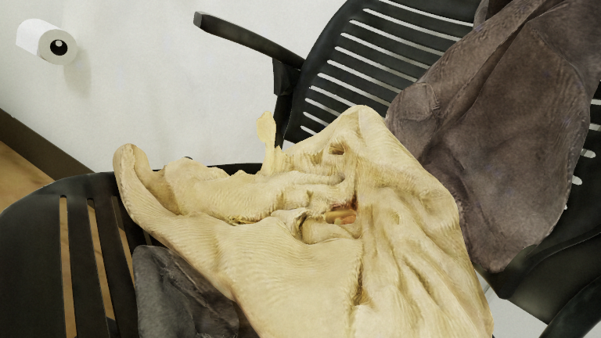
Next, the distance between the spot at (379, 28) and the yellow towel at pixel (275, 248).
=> around 0.410m
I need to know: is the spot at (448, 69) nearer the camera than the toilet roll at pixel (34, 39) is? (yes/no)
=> yes
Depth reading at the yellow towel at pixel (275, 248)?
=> around 0.305m
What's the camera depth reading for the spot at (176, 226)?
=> around 0.330m
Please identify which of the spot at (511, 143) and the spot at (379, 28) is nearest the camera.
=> the spot at (511, 143)
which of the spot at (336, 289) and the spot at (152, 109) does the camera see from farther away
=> the spot at (152, 109)
